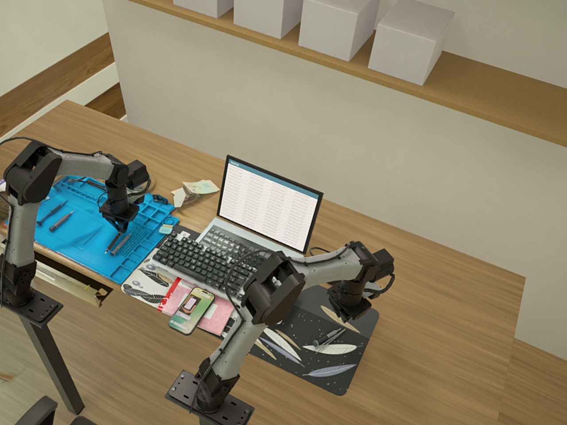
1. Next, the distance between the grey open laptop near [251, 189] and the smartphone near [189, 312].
approximately 41 cm
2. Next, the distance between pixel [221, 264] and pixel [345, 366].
approximately 46 cm
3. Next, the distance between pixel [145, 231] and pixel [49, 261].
approximately 32 cm
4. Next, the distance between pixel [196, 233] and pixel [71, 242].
approximately 38 cm
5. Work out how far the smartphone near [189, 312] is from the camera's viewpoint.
approximately 141 cm
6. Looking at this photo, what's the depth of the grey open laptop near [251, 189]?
approximately 156 cm
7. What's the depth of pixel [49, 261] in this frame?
approximately 163 cm
